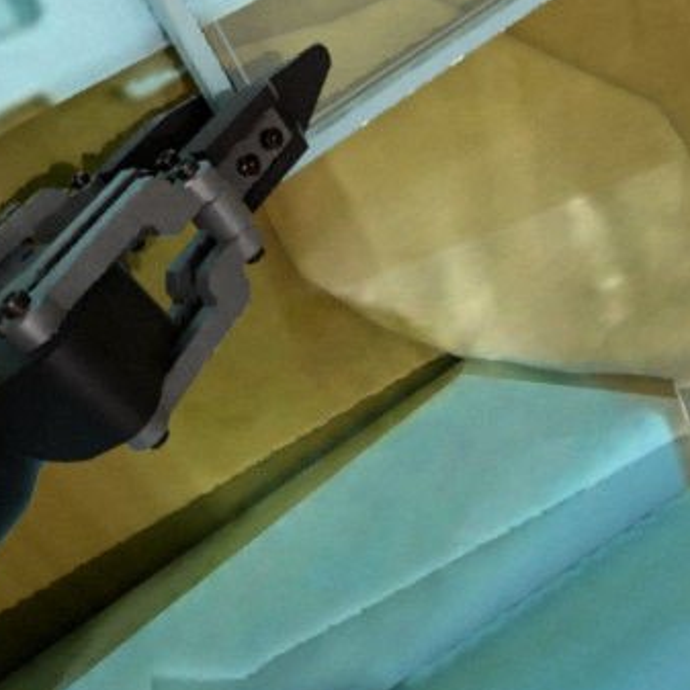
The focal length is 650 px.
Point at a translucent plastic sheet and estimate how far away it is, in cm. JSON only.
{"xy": [449, 183], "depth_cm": 27.3}
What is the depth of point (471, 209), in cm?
28.1
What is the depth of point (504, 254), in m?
0.30
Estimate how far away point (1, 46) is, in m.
0.20
